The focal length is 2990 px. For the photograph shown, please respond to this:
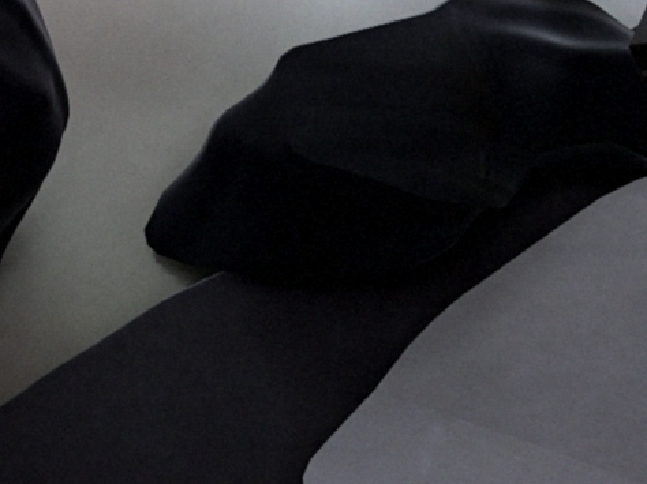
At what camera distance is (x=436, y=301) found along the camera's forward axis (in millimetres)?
986

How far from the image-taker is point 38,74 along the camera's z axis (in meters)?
0.975

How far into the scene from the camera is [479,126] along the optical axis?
1001mm

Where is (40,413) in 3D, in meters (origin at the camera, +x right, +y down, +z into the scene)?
(-0.090, 0.054, 0.948)

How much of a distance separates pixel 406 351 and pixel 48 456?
119 millimetres

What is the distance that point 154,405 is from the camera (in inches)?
37.39

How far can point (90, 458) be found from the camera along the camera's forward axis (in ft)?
3.055

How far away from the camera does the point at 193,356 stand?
96.7 centimetres

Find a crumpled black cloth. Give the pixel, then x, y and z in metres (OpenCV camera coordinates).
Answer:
(376, 112), at (0.018, -0.044, 1.003)

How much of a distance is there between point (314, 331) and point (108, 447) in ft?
0.275

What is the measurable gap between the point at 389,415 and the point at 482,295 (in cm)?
6.8

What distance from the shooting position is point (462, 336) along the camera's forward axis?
95.8 centimetres

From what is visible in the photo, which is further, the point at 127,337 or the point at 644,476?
the point at 127,337

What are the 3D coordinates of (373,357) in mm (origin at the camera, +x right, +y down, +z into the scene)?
(16, 37, 965)

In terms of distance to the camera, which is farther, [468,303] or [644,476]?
[468,303]

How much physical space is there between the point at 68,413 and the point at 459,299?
0.133 m

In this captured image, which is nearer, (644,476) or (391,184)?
(644,476)

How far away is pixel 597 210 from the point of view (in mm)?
1010
